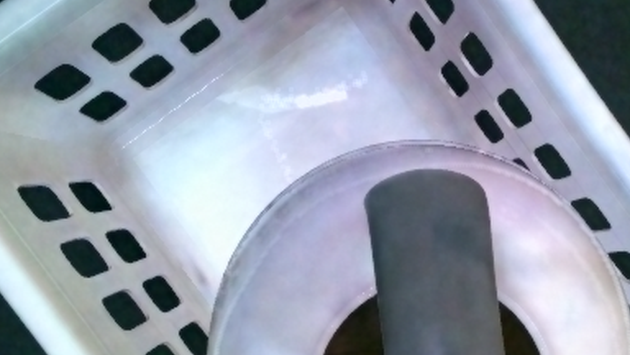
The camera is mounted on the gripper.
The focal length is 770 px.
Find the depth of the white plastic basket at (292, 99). Around 36 cm
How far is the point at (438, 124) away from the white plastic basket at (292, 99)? Around 7 cm
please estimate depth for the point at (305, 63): Around 36 cm
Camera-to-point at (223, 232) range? Around 36 cm
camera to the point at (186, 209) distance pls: Around 36 cm
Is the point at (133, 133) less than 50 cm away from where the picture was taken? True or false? True
